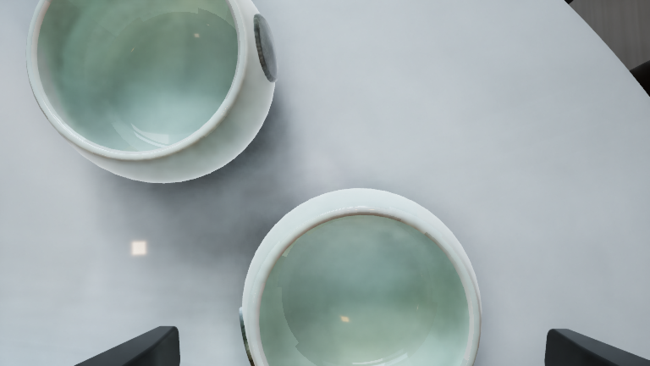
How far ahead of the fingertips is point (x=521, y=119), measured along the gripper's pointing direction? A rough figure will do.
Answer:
6 centimetres
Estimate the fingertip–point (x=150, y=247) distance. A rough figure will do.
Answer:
8 centimetres
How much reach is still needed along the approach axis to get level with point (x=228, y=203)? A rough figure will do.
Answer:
5 centimetres
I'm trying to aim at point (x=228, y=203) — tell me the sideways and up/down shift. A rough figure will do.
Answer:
4 centimetres left, then 2 centimetres up
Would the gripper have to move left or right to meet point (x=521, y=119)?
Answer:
right
